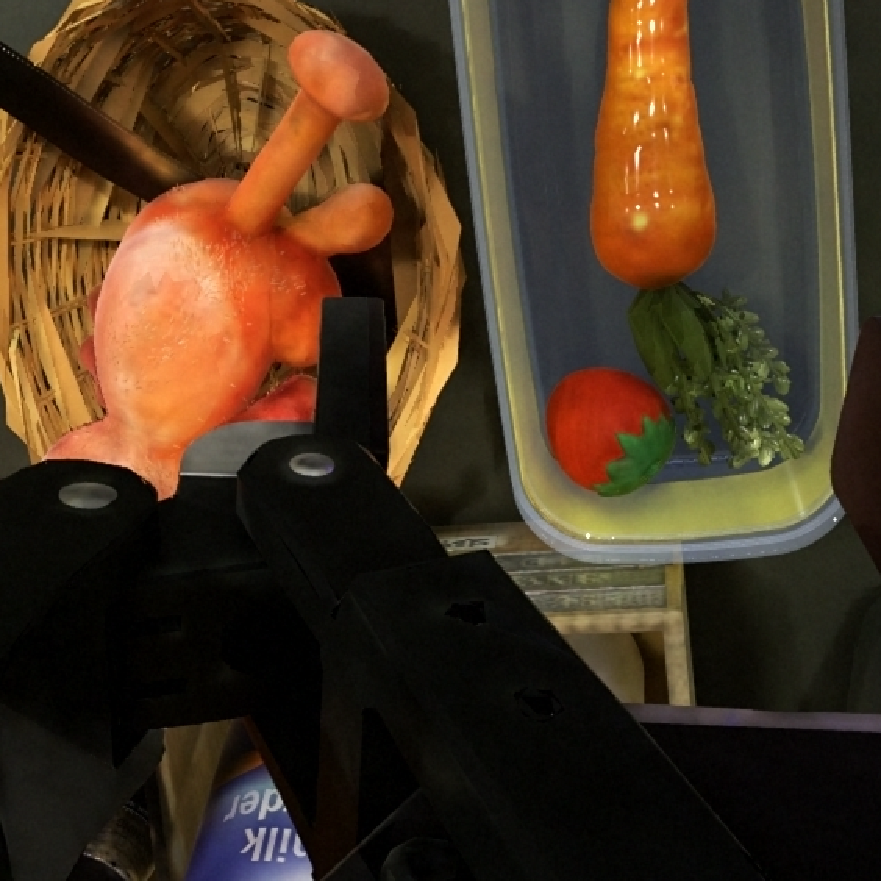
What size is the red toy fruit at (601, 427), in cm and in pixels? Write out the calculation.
Physical span ≈ 4.7 cm
Opposite edges: (548, 401), (667, 460)
Apparent span = sqrt((667 - 548)^2 + (460 - 401)^2) = 133 px
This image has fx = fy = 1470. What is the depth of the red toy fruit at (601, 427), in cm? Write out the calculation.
Distance from the camera = focal length * physical span / apparent span = 1470 * 4.7 / 133 = 51.9 cm
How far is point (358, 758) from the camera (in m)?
0.102
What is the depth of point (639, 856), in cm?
7.7
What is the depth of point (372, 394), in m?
0.139
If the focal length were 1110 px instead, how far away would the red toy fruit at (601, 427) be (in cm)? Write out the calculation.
Distance from the camera = focal length * physical span / apparent span = 1110 * 4.7 / 133 = 39.2 cm
